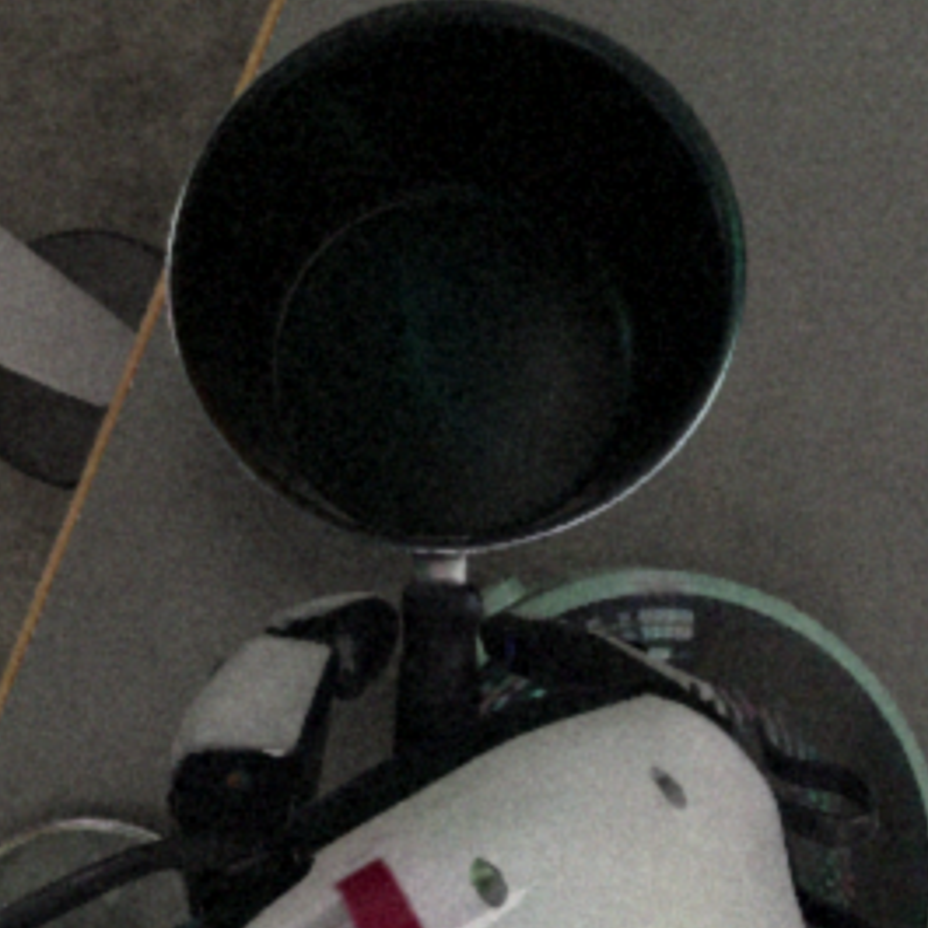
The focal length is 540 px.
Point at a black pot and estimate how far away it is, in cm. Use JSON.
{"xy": [456, 362], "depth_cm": 26.0}
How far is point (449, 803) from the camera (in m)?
0.072
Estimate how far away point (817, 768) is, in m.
0.089
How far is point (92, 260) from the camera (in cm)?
90.1
